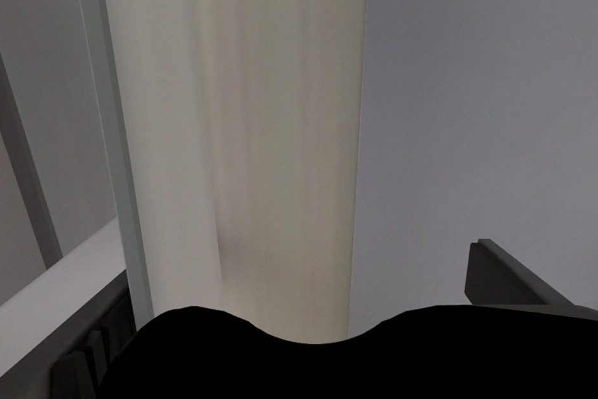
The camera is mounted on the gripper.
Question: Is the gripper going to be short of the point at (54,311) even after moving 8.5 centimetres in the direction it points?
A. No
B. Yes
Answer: B

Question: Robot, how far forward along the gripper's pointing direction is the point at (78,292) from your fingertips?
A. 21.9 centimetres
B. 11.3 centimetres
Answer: A

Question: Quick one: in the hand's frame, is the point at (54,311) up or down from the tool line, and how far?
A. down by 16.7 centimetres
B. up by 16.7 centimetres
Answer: A

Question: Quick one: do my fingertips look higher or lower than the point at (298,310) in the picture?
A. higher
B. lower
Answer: A

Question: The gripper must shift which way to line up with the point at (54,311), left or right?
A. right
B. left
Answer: B

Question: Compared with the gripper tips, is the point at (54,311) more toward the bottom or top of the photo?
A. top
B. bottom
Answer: B

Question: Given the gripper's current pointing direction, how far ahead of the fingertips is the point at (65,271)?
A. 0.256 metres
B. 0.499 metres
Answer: A

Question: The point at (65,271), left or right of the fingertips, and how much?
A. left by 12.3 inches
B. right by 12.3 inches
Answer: A

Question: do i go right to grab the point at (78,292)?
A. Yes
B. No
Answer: B

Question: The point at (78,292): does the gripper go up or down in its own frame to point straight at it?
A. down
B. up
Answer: A

